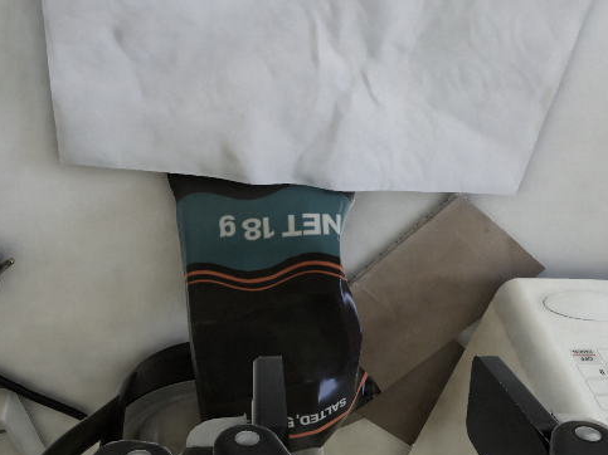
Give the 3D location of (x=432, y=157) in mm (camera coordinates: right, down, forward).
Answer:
(75, -41, 398)

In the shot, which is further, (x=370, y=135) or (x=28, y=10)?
(x=370, y=135)

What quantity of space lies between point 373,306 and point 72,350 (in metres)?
0.219

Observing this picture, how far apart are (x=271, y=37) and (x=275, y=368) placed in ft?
0.789

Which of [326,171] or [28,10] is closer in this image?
[28,10]

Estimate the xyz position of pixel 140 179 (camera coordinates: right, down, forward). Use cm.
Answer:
(-9.7, -2.9, 40.5)

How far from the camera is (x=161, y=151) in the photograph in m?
0.375

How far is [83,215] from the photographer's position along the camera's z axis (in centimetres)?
41.7

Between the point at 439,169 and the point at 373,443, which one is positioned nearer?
the point at 439,169

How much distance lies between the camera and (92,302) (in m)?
0.462

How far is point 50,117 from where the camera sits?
37.4cm

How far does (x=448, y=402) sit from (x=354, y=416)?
87 millimetres

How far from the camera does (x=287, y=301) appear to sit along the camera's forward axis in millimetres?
388

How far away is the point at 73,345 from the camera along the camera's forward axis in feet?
1.591

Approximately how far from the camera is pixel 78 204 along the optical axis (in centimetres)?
41.1

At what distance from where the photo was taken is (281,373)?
0.152m

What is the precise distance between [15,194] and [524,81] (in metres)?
0.302
